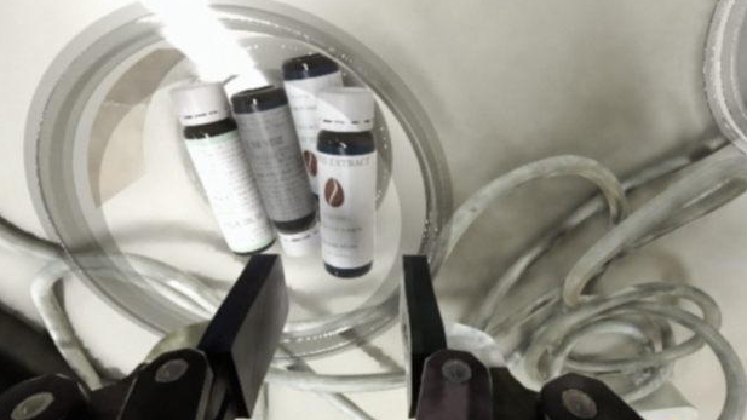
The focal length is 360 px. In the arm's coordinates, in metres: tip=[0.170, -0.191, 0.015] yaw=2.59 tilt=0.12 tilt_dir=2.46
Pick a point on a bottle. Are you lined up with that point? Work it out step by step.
Bottle: at (342, 217)
Spot straight below the gripper: (340, 213)
Offset right in the picture: about 0.000 m
Offset up in the picture: about -0.001 m
Picture right, in the arm's axes = (cos(yaw), sin(yaw)) = (cos(2.59), sin(2.59)) = (-0.852, 0.524)
Picture up, in the arm's axes = (-sin(yaw), cos(yaw)) = (-0.524, -0.852)
Move = offset right * picture right + offset up * picture up = 0.000 * (-0.852, 0.524) + (-0.001) * (-0.524, -0.852) = (0.001, 0.001) m
Target = tip + move = (0.170, -0.191) + (0.001, 0.001) = (0.171, -0.190) m
Length of the move = sqrt(0.001^2 + 0.001^2) = 0.001 m
Lined up (within 0.02 m)? 0.001 < 0.02, so yes
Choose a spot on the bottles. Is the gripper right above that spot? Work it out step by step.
Bottles: at (277, 187)
Spot straight below the gripper: (340, 213)
Offset right in the picture: about -0.027 m
Offset up in the picture: about 0.004 m
Picture right, in the arm's axes = (cos(yaw), sin(yaw)) = (cos(2.59), sin(2.59)) = (-0.852, 0.524)
Picture up, in the arm's axes = (-sin(yaw), cos(yaw)) = (-0.524, -0.852)
Move = offset right * picture right + offset up * picture up = -0.027 * (-0.852, 0.524) + 0.004 * (-0.524, -0.852) = (0.021, -0.018) m
Target = tip + move = (0.170, -0.191) + (0.021, -0.018) = (0.191, -0.209) m
Length of the move = sqrt(0.021^2 + (-0.018)^2) = 0.028 m
Lined up (within 0.02 m)? 0.028 >= 0.02, so no
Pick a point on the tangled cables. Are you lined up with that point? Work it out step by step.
Tangled cables: at (745, 173)
Spot straight below the gripper: (340, 213)
Offset right in the picture: about 0.157 m
Offset up in the picture: about 0.016 m
Picture right, in the arm's axes = (cos(yaw), sin(yaw)) = (cos(2.59), sin(2.59)) = (-0.852, 0.524)
Picture up, in the arm's axes = (-sin(yaw), cos(yaw)) = (-0.524, -0.852)
Move = offset right * picture right + offset up * picture up = 0.157 * (-0.852, 0.524) + 0.016 * (-0.524, -0.852) = (-0.142, 0.069) m
Target = tip + move = (0.170, -0.191) + (-0.142, 0.069) = (0.028, -0.122) m
Length of the move = sqrt((-0.142)^2 + 0.069^2) = 0.158 m
Lined up (within 0.02 m)? 0.158 >= 0.02, so no
